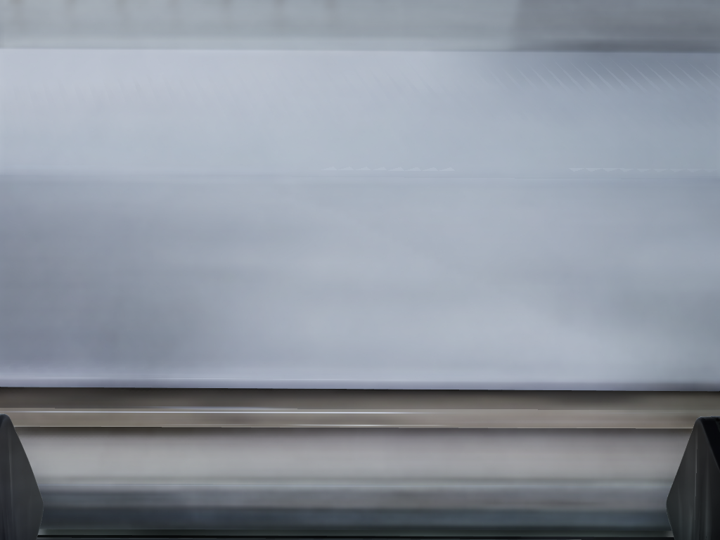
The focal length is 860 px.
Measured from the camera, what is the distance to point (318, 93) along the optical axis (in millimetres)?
188

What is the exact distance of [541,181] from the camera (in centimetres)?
18.5

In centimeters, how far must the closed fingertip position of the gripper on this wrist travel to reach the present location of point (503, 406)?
4.7

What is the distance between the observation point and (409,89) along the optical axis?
18.9 cm

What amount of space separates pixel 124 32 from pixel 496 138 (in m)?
0.088

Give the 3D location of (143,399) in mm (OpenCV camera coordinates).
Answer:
(-41, 24, 162)

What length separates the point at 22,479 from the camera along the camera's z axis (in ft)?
0.369

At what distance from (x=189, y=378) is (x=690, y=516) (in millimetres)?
91

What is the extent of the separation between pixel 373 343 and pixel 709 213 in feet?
0.251

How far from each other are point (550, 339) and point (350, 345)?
1.52 inches

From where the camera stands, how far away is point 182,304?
0.170 meters

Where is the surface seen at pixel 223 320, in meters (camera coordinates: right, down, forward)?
(-0.026, 0.010, 0.168)

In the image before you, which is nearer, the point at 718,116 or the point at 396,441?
the point at 396,441

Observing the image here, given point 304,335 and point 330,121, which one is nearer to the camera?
point 304,335

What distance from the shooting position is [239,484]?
0.156 m

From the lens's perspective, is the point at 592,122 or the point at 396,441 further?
the point at 592,122

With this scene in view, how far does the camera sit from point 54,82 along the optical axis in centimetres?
18.9

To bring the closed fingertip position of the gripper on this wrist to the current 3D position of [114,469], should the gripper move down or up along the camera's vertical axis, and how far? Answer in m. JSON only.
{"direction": "down", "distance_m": 0.020}

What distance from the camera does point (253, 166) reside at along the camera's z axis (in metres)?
0.185

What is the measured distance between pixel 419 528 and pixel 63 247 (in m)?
0.090

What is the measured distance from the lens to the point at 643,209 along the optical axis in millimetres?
181

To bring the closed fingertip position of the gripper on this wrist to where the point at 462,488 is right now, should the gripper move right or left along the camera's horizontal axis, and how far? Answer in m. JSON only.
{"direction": "right", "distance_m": 0.019}

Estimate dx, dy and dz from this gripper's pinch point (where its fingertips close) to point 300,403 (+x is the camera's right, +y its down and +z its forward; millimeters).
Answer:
(-10, 9, 37)

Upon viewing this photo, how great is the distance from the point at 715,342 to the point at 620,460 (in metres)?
0.030

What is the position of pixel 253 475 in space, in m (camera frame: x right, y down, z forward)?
(-0.019, 0.038, 0.157)
